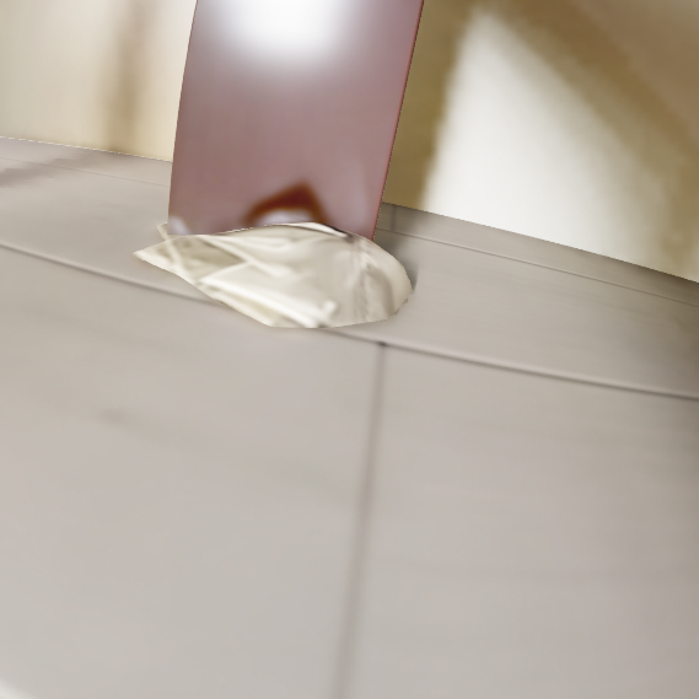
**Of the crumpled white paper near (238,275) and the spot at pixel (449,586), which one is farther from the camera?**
crumpled white paper near (238,275)

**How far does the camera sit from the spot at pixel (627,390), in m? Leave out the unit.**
0.179

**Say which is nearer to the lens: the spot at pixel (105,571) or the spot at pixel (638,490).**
spot at pixel (105,571)

